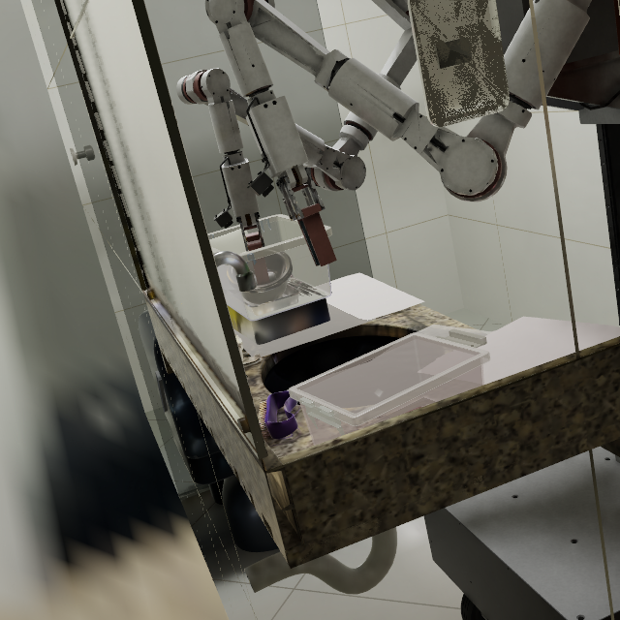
**Question:** Identify the one closer to the camera: the white sheet near (359, 304) or the purple nail brush near (271, 409). Tell me briefly.
**Answer:** That's the purple nail brush.

**Question:** Identify the one closer to the camera: the spot at pixel (416, 115) or the spot at pixel (482, 558). Tell me briefly.
**Answer:** That's the spot at pixel (416, 115).

**Question:** Identify the one closer to the camera: the spot at pixel (144, 161) or the spot at pixel (228, 534). Tell me briefly.
**Answer:** That's the spot at pixel (144, 161).

**Question:** Identify the one closer to the camera: the spot at pixel (492, 154) or the spot at pixel (79, 13). Tell me briefly.
**Answer:** That's the spot at pixel (492, 154).

**Question:** Now find how far the white sheet near (359, 304) is from the purple nail brush near (271, 409). (Unit: centimetres) Tell me briefly.
**Answer:** Roughly 45.9 cm in a straight line.

